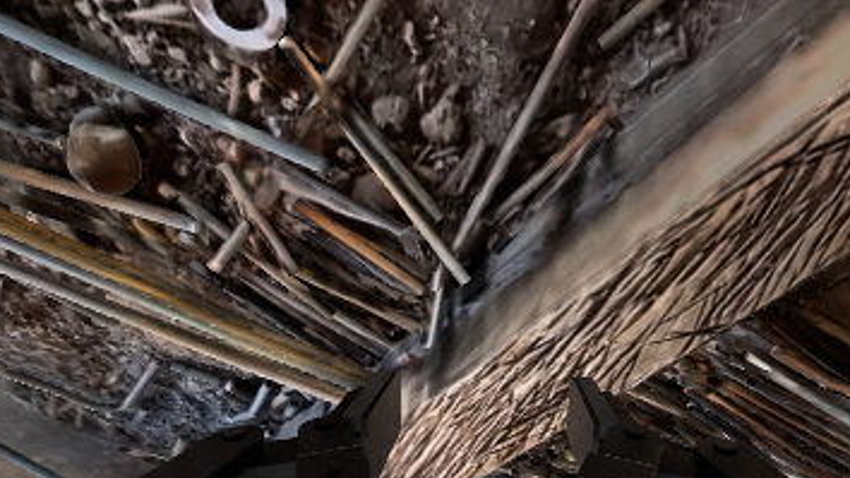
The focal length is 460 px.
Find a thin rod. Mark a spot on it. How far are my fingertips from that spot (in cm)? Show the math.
Where the fingertips would meet: at (483, 406), depth: about 15.1 cm
Thin rod: at (558, 157), depth: about 23.9 cm
Ahead = object depth - fingertip depth = 23.9 - 15.1 = 8.8 cm
Right of the fingertips: about 3.8 cm
Down from the fingertips: about -11.0 cm
Total distance = sqrt(ahead^2 + right^2 + down^2) = sqrt(8.8^2 + 3.8^2 + (-11.0)^2) = 14.6 cm
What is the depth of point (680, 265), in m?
0.203
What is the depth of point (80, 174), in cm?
22.3
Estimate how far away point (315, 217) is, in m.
0.244
